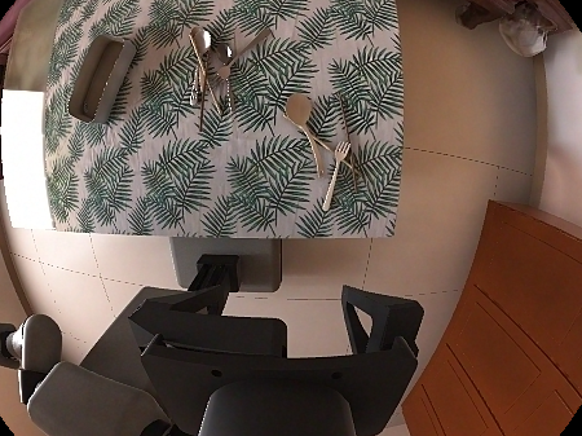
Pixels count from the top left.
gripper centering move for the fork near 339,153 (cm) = 11.1 right, 11.5 up
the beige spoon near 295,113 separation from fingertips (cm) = 38.6
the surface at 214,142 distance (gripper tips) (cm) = 39.9
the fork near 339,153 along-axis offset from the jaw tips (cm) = 33.5
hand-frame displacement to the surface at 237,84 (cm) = 10.0 left, 26.2 up, 33.5 forward
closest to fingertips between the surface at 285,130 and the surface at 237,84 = surface at 285,130
